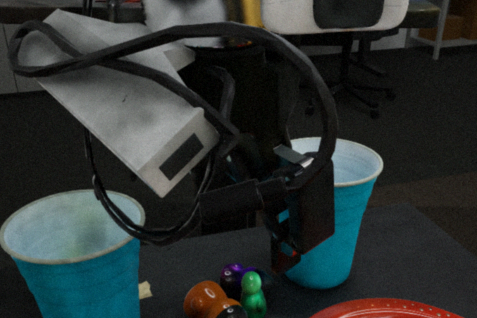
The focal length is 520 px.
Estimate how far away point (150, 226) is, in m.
1.989
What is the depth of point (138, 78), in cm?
22.4
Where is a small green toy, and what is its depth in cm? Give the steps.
Pixel: (249, 283)
Endpoints: (240, 299), (263, 294)
Size in pixels = √((263 − 240)² + (299 − 294)²) = 24 px
True size ≈ 2.0 cm
Distance = focal length × true size / size in pixels = 520 × 2.0 / 24 = 43.3 cm
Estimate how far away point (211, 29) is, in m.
0.179
